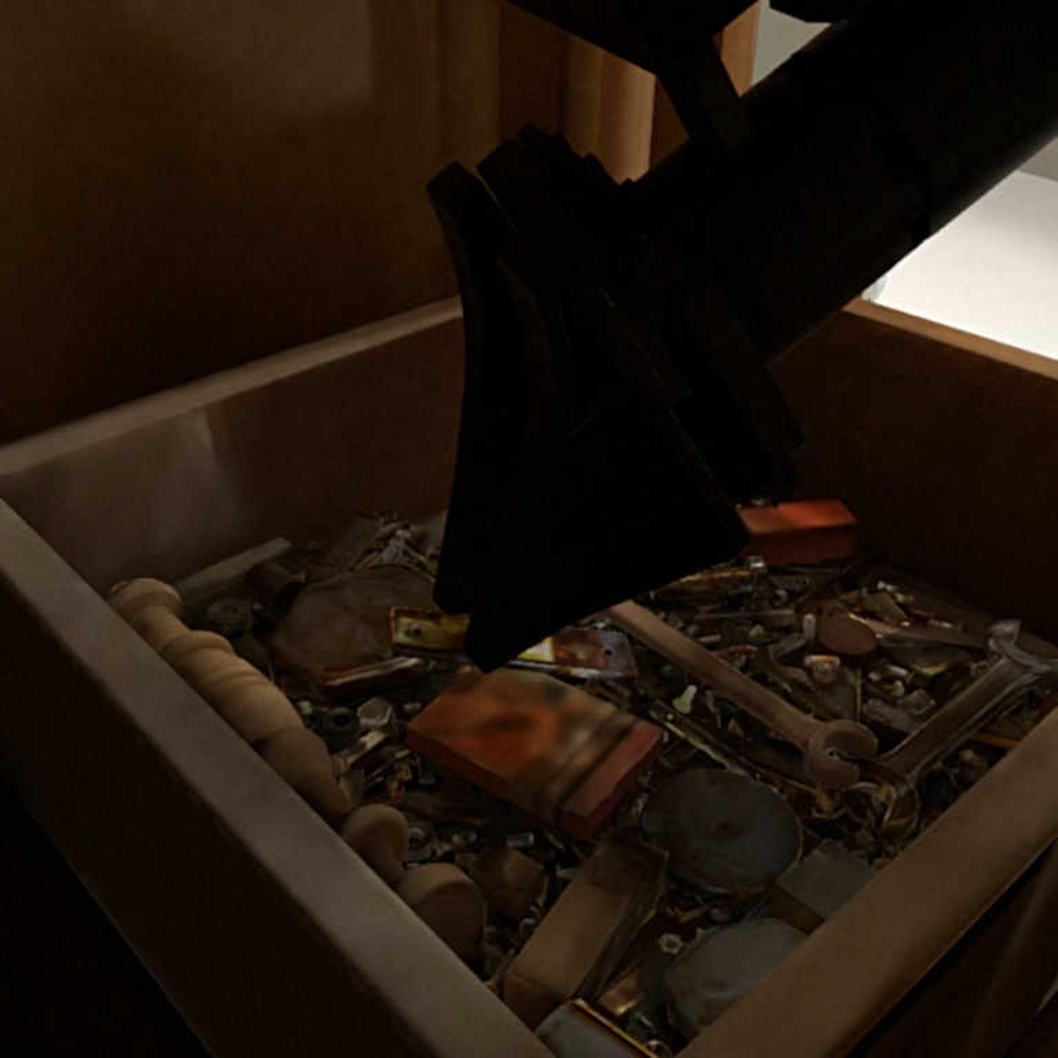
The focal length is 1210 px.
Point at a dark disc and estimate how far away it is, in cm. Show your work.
Location: (763, 842)
Endpoints: (639, 823), (801, 846)
Apparent size = sqrt((801 - 639)**2 + (846 - 823)**2) = 164 px
True size ~ 4.5 cm
Depth = focal length * true size / apparent size = 1210 * 4.5 / 164 = 33.2 cm
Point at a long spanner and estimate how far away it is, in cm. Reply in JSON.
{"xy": [803, 732], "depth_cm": 36.4}
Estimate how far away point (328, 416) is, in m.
0.44
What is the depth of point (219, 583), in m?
0.41
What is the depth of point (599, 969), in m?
0.29
